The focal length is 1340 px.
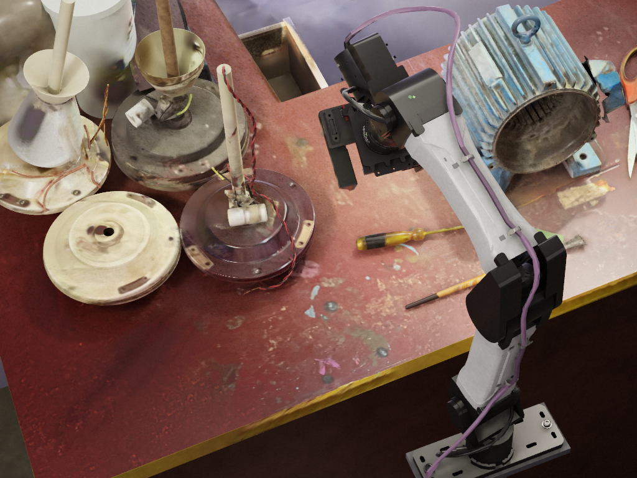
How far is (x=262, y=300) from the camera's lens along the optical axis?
6.590 feet

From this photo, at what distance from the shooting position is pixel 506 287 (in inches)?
56.54

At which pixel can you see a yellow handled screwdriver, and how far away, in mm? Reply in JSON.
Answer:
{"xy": [371, 244], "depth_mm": 2042}

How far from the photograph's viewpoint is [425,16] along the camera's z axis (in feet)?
9.29

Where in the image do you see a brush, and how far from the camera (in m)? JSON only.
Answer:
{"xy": [461, 285], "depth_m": 1.995}

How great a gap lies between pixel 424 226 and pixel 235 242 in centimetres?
30.4

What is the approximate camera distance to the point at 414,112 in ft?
4.87

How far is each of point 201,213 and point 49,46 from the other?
1.244 feet

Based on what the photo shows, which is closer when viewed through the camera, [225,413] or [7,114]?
[225,413]

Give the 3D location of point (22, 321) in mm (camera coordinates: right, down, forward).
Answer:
(-444, 124, 2008)

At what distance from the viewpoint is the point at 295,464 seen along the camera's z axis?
2.15 metres

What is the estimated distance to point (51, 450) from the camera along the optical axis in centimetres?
186.6

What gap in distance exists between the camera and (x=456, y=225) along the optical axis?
2.08m

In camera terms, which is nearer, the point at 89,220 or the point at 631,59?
the point at 89,220

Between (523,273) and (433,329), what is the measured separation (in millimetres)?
520

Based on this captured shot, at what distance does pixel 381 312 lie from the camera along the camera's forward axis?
1.98 meters

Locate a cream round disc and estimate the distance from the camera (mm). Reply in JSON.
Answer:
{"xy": [103, 261], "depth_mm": 1969}

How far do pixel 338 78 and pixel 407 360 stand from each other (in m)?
1.08

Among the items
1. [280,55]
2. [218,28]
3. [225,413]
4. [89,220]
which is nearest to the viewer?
[225,413]

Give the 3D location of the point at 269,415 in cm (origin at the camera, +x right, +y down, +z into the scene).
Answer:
(-7.0, 24.8, 188.3)
